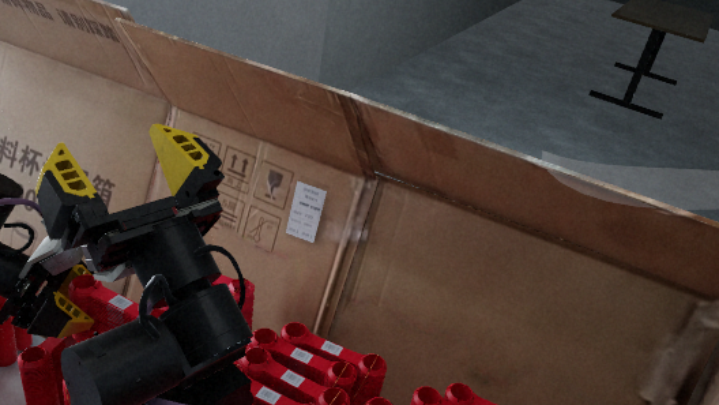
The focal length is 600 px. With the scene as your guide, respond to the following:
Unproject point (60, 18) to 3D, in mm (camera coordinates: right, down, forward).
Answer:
(-479, -295, 982)

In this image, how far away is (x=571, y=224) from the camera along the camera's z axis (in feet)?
2.42

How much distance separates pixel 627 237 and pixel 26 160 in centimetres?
104.9

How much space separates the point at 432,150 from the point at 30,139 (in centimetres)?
80.8

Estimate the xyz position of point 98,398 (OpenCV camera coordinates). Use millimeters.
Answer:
(-166, 125, 384)

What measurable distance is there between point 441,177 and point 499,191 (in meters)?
0.09

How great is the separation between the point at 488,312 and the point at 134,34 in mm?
646

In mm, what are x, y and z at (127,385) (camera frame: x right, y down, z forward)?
(-152, 119, 395)

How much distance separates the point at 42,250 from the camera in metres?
0.72

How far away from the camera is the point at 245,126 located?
955mm

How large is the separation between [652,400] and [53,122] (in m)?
1.09

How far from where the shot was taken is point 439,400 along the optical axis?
0.73 m

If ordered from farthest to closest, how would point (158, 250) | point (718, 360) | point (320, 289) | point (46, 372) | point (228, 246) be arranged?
point (228, 246) → point (320, 289) → point (46, 372) → point (718, 360) → point (158, 250)

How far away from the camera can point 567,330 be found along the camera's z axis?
799 millimetres

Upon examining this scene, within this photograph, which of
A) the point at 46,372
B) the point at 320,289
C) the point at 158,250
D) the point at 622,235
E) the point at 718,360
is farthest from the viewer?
the point at 320,289

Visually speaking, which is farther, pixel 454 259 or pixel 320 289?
pixel 320 289

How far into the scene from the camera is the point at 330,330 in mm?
945

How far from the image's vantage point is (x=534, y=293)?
2.666 feet

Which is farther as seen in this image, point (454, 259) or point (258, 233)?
point (258, 233)

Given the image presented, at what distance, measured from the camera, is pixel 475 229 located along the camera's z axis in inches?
32.98

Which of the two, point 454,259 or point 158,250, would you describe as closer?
point 158,250

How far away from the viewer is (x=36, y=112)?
3.720ft

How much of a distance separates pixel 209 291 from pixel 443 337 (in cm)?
49.9
